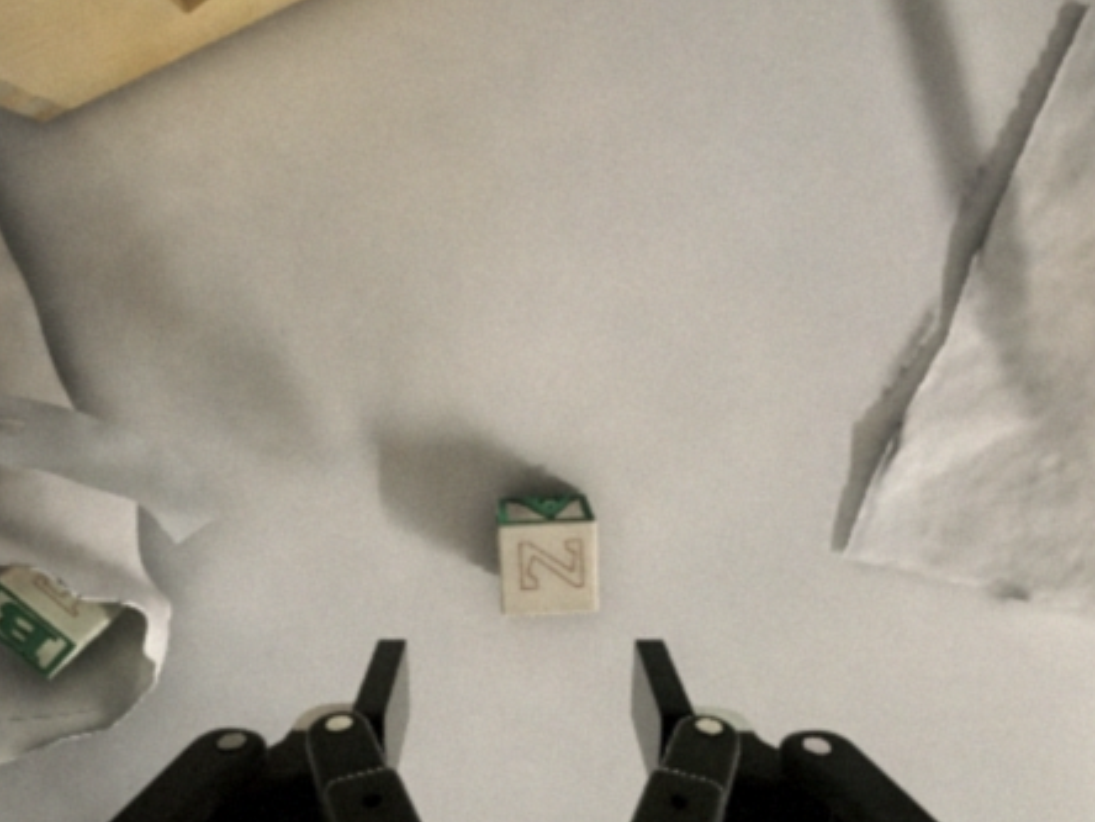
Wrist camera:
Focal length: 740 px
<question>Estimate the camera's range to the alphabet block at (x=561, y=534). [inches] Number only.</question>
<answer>8.7</answer>
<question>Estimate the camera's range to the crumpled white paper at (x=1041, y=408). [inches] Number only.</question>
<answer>9.5</answer>
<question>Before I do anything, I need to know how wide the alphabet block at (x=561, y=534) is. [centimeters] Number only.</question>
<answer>3.0</answer>
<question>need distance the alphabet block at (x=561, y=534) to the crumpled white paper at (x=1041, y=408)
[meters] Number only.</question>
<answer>0.164</answer>
